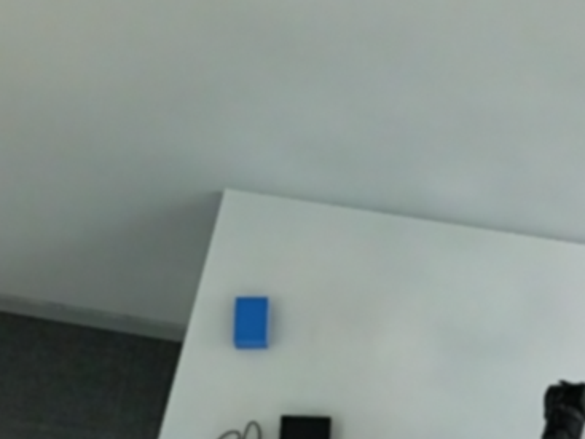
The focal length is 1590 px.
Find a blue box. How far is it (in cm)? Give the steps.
Location: (244, 308)
Endpoints: (251, 297), (251, 349)
Apparent size = 349 - 297 = 52 px
Physical size: about 9.6 cm
Distance from the camera = focal length * physical size / apparent size = 1590 * 9.6 / 52 = 293.5 cm
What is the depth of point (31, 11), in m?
2.642
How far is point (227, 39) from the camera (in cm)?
258.7
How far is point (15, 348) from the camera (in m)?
3.778
